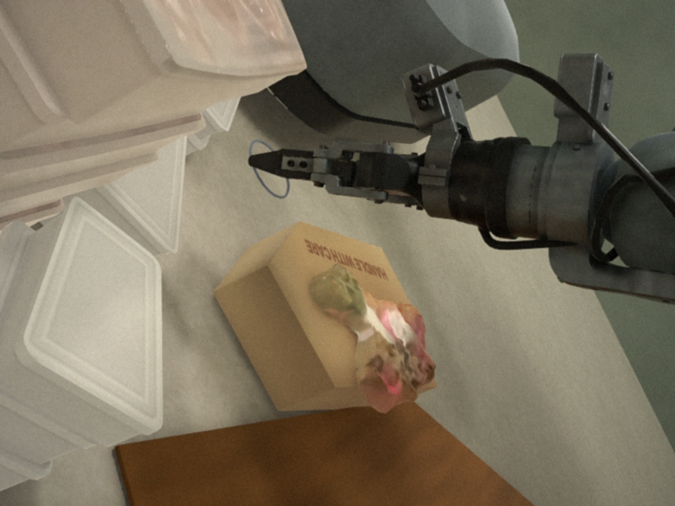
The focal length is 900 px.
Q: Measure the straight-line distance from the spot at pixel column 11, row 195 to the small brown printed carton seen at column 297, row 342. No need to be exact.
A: about 38 cm
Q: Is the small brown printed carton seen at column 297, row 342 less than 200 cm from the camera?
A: yes
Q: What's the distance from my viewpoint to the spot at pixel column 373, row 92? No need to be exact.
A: about 102 cm
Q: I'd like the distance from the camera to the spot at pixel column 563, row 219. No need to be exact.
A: about 56 cm
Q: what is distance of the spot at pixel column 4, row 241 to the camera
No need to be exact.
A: about 48 cm
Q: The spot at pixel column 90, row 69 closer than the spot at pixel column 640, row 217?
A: yes
